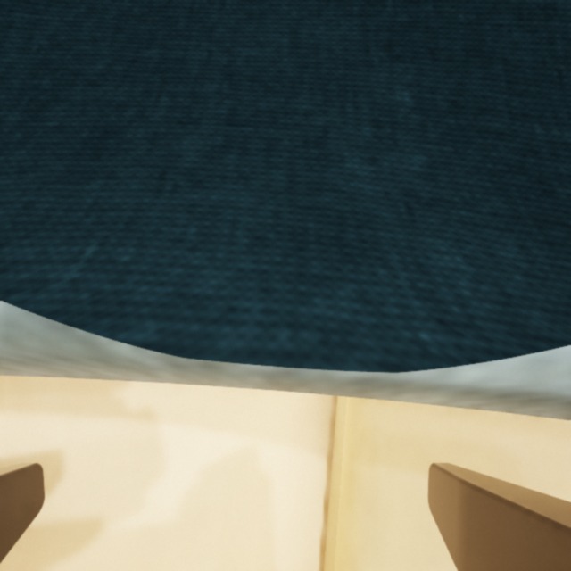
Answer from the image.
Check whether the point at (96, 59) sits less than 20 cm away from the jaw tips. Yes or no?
yes
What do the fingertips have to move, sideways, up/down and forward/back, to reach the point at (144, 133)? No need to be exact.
left: 2 cm, up: 8 cm and forward: 2 cm
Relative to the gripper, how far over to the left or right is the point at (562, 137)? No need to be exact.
right: 8 cm
